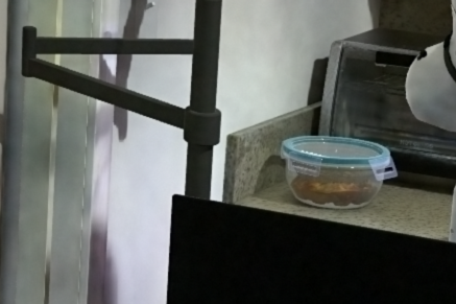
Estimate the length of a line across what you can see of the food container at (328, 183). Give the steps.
True size ≈ 14.0 cm
Edge pixels: (286, 176), (377, 192)
Size in the image = √((377 - 286)² + (192 - 176)²) = 92 px
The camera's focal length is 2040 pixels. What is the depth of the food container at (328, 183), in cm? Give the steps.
Distance from the camera = focal length · true size / size in the image = 2040 · 14.0 / 92 = 310.4 cm
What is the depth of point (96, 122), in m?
2.637
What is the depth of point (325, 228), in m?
2.135
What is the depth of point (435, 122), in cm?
253.7
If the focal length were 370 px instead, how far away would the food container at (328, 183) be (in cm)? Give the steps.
Distance from the camera = focal length · true size / size in the image = 370 · 14.0 / 92 = 56.3 cm
